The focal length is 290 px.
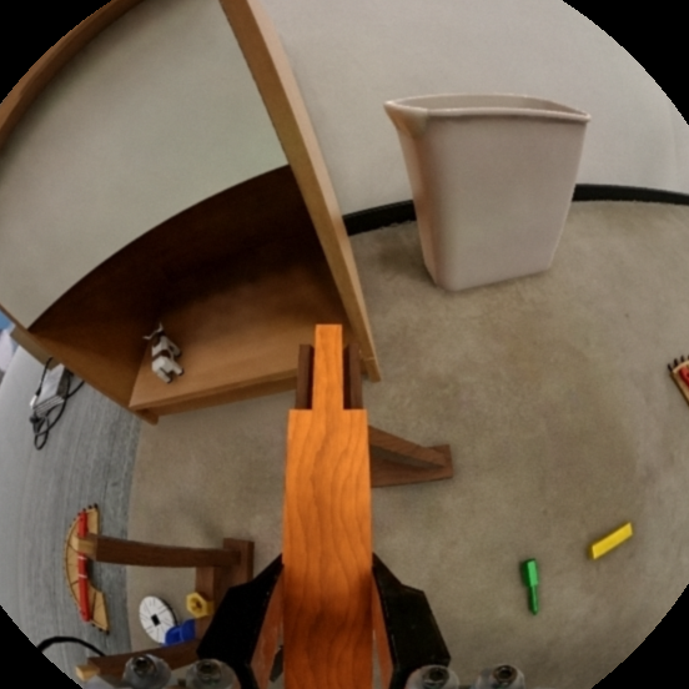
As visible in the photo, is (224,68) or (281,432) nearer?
(224,68)

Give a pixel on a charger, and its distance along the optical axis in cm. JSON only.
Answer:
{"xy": [53, 390], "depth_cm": 56.0}

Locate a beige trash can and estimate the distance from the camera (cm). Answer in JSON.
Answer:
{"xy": [499, 201], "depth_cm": 29.2}

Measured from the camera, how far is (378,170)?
48.0cm

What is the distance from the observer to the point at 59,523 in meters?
0.337

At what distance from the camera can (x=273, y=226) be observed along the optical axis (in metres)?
0.489

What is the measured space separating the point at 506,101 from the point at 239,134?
411 millimetres

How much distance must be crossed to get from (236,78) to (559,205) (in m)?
0.410

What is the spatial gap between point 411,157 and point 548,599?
1.708 ft

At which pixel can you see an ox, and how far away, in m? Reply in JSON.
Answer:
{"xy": [160, 360], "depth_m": 0.335}

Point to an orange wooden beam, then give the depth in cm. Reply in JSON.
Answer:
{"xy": [313, 556], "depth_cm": 7.7}

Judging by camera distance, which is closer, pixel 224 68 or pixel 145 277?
pixel 224 68

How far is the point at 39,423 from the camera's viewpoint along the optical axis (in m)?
0.570

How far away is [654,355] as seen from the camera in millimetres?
262

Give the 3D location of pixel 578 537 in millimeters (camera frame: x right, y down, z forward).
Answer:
(255, 204, 188)

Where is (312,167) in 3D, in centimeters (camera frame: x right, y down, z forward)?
(-1.9, -11.0, 15.7)

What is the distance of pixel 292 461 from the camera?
0.097 m

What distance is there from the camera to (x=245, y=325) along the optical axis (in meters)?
0.391

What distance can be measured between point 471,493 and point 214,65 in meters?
0.408

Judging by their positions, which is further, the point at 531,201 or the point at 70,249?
the point at 531,201

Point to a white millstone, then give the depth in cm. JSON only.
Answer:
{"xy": [152, 617], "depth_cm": 20.3}

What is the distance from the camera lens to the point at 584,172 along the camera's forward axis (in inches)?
17.69
